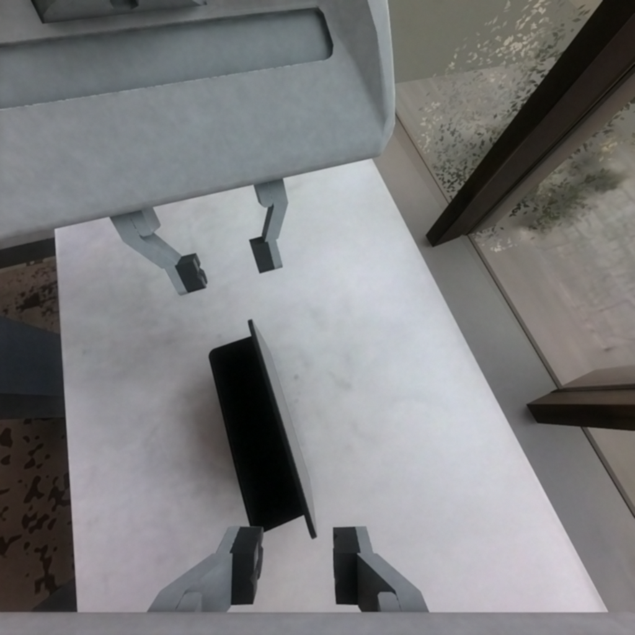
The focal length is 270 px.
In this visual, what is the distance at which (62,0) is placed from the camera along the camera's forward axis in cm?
7.9

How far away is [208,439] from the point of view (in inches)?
9.56

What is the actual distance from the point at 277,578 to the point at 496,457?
0.22m

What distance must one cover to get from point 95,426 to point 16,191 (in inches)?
8.61

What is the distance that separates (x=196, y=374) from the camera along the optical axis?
0.26m

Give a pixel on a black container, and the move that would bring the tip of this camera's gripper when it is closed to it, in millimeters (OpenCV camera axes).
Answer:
(274, 448), offset (-31, 21, 124)

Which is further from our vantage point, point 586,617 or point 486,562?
point 486,562

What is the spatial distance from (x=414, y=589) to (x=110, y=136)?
191 millimetres

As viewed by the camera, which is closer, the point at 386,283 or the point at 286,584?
the point at 286,584

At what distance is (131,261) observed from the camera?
29.4 cm

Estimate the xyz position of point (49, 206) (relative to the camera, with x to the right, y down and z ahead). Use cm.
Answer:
(-10.8, -4.5, 10.6)

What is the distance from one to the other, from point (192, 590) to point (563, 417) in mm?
1138

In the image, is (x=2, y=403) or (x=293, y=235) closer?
(x=293, y=235)

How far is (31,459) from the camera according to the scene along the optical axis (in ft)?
2.83

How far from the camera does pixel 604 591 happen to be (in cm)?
79.9

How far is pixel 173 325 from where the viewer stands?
27.4 centimetres

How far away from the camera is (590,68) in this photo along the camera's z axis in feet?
1.78

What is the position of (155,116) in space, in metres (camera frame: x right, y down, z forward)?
(-0.063, -0.078, 0.103)
